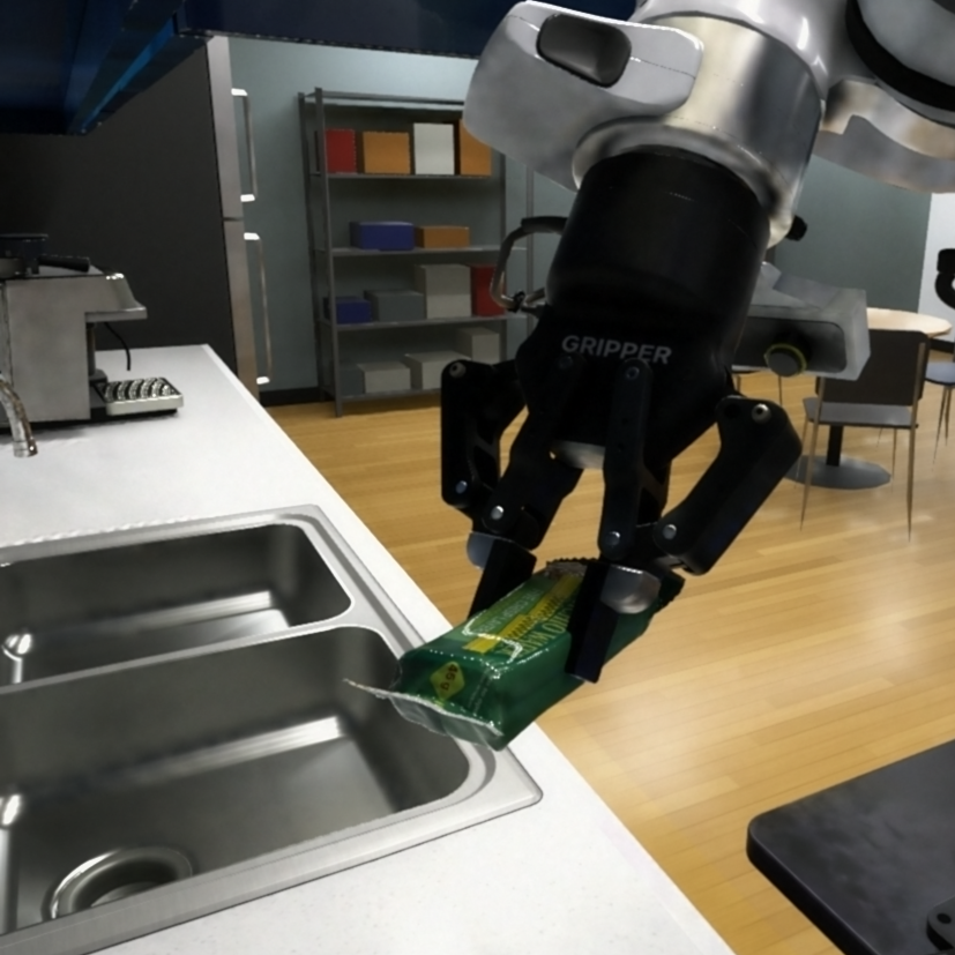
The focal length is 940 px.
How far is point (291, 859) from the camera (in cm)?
71.7
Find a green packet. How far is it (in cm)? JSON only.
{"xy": [509, 676], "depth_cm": 27.1}
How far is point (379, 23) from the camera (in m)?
0.51
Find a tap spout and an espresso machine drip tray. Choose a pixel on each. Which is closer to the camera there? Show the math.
Tap spout: at (17, 419), depth ~ 101.4 cm
Espresso machine drip tray: at (119, 396), depth ~ 195.5 cm
Comparison: 101.4 < 195.5
Closer: tap spout
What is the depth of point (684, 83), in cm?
32.0
